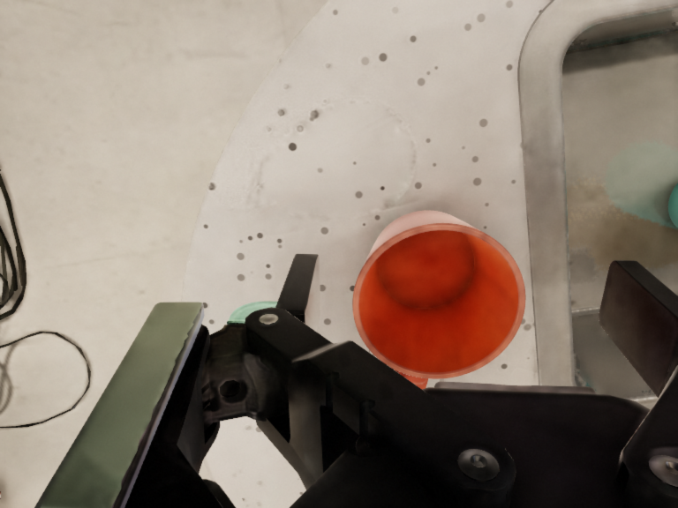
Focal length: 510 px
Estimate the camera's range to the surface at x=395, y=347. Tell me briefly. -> 7.5 inches or so.
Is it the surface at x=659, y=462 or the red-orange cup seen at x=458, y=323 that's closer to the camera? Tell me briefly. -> The nearer one is the surface at x=659, y=462.
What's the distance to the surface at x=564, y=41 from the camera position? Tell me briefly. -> The depth is 7.1 inches.
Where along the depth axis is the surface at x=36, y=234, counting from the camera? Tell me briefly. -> The surface at x=36, y=234 sits about 32.4 inches away.
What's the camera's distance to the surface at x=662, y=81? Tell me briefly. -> About 9.7 inches.
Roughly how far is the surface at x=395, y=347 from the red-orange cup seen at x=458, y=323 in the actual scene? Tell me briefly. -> Roughly 1.2 inches.
